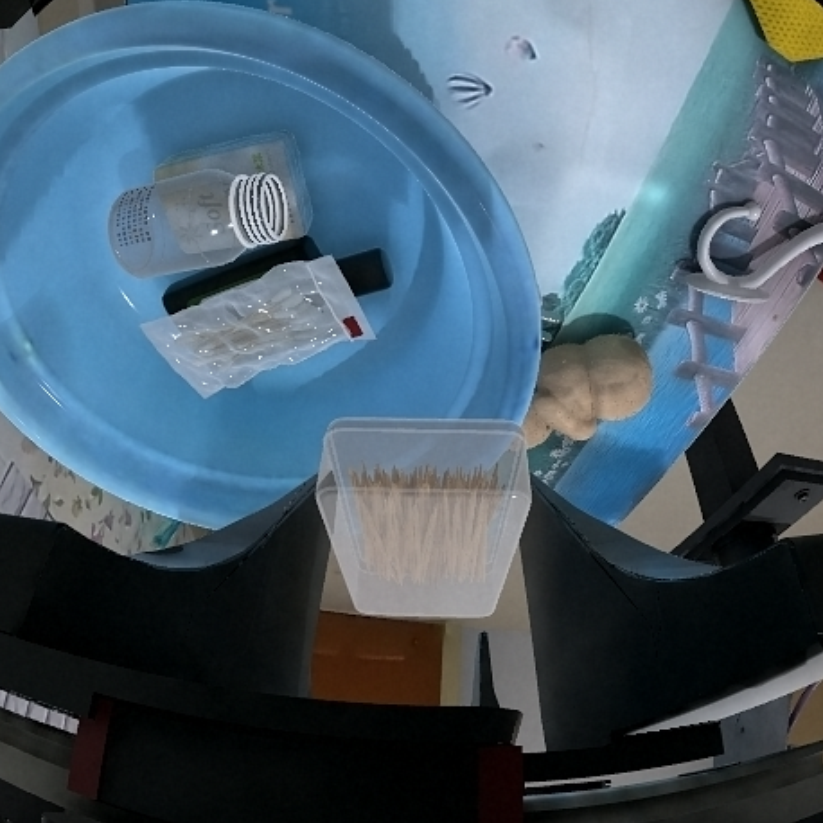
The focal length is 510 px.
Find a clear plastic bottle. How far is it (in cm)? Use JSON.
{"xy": [168, 227], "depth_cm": 17.0}
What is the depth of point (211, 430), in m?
0.283
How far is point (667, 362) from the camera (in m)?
0.286
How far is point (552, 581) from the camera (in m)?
0.108
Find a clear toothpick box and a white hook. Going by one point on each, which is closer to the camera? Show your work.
Clear toothpick box: pixel (469, 491), depth ≈ 12.1 cm
White hook: pixel (750, 286), depth ≈ 21.6 cm
Depths: 12.1 < 21.6
Answer: clear toothpick box
